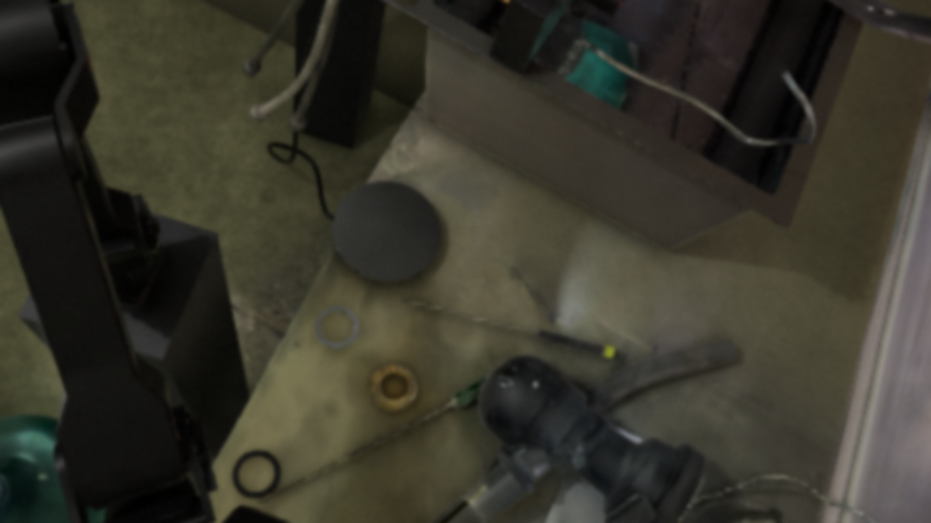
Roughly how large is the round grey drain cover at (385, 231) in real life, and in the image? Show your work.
Real size ~ 11.3 cm
Edges: (332, 231), (441, 231)
Apparent size = 441 - 332 = 109 px
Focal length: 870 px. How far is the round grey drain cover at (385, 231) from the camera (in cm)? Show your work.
Distance = focal length * real size / apparent size = 870 * 11.3 / 109 = 90.2 cm
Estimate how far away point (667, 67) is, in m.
1.084
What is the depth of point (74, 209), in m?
0.472
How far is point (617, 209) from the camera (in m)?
0.950
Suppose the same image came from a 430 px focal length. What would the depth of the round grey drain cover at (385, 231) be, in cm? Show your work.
Distance = focal length * real size / apparent size = 430 * 11.3 / 109 = 44.6 cm
